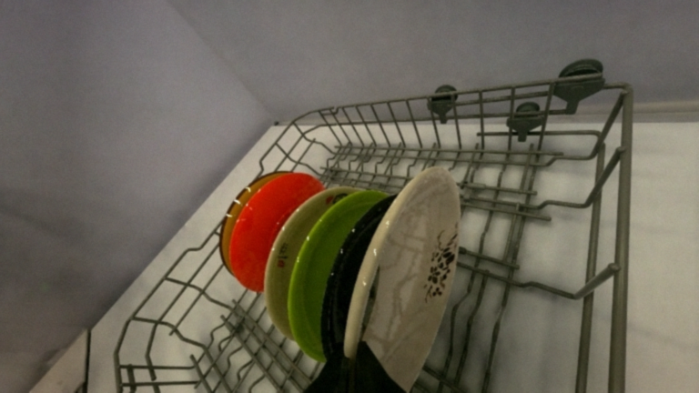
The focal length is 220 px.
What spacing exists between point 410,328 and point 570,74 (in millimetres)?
263

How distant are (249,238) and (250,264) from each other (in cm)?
2.8

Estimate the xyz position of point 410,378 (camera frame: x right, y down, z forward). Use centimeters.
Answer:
(4.3, 12.7, 15.3)

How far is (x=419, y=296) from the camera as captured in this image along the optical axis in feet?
0.593

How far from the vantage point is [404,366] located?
0.156 metres

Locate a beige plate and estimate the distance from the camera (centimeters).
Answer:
(424, 260), 17.8 centimeters

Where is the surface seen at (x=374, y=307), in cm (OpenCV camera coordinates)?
(1.4, 6.2, 12.3)

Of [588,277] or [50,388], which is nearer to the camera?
[588,277]

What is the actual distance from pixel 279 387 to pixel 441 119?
14.70 inches

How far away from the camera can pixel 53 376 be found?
484 mm

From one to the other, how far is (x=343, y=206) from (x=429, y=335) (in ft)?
0.414

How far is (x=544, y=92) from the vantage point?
0.213 meters

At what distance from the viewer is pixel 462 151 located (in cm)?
30.4

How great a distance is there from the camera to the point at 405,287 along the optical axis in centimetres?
15.5

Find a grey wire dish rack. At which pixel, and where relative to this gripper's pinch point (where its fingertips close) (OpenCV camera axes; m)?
[586, 72], offset (0.206, -0.172, 0.093)

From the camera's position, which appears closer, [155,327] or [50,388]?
[155,327]

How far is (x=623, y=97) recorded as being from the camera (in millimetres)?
166

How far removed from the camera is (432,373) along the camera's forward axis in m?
0.191

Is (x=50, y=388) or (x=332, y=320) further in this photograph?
(x=50, y=388)
